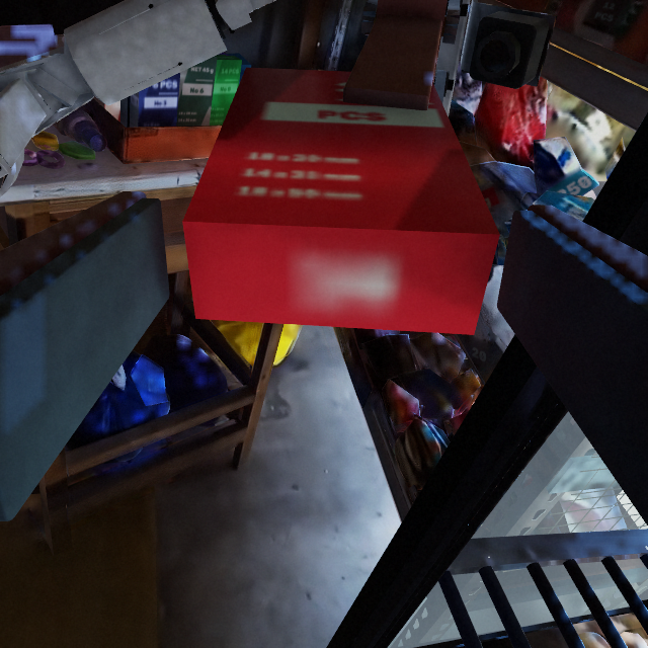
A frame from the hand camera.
TCP correction for pixel (298, 101): Left 0.9 cm / up 2.4 cm.
offset from gripper axis to pixel (520, 387): Right 11.3 cm / down 14.1 cm.
L/R of pixel (381, 16) w.r.t. gripper: Right.
pixel (298, 101) depth: 13.6 cm.
pixel (381, 16) ahead of fingertips along the tool axis: 9.6 cm.
